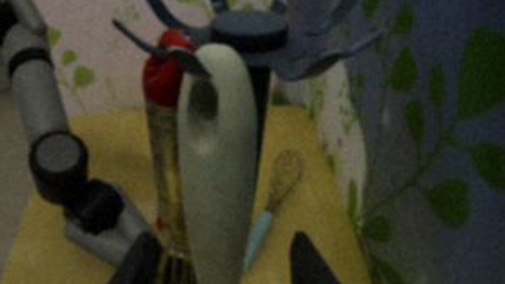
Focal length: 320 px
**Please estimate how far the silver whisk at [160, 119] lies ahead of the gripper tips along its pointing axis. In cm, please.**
~2.5 cm

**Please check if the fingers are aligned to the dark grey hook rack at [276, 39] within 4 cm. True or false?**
false

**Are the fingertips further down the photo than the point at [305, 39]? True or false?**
true

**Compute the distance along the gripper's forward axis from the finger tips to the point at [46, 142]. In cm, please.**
~16.4 cm

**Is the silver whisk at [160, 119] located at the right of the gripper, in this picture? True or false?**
false

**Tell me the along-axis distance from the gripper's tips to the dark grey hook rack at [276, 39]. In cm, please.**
~3.4 cm

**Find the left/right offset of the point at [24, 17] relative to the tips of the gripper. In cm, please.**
26.5 cm left

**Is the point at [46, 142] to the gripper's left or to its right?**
left

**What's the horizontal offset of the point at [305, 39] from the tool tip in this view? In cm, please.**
2.9 cm right

